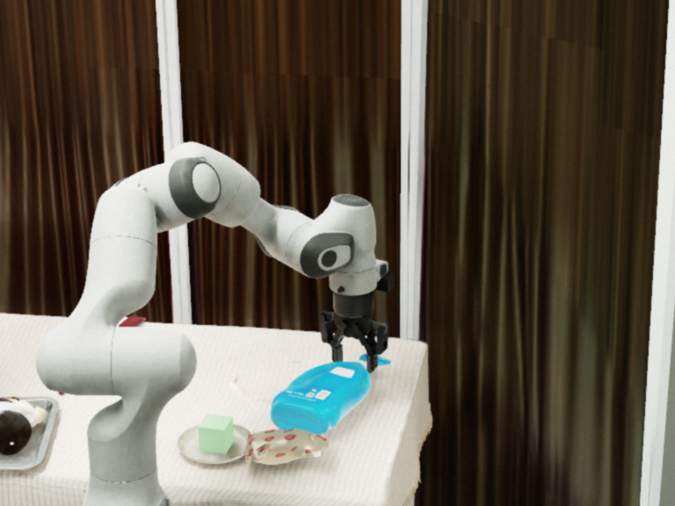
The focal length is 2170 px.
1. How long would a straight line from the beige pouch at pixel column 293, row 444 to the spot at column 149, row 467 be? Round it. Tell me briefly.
Looks like 0.4 meters.
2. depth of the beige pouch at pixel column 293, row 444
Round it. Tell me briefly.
3.8 meters, roughly.
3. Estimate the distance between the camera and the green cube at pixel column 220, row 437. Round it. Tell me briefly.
It's 3.9 meters away.
